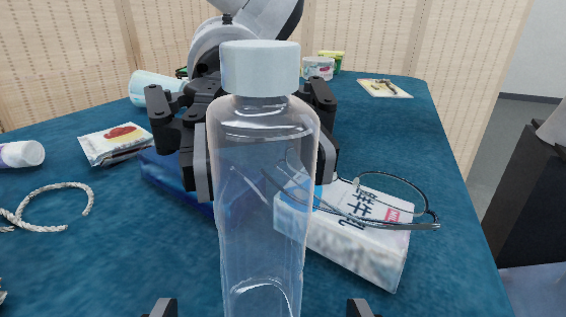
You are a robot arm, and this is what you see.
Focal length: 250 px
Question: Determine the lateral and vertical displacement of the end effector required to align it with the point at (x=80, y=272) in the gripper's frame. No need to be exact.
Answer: left 6 in and down 2 in

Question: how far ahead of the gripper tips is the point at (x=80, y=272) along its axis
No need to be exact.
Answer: 3 in

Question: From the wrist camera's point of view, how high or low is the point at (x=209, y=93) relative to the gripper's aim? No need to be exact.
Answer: up 4 in

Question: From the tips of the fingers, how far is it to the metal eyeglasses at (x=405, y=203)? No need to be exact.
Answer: 6 in

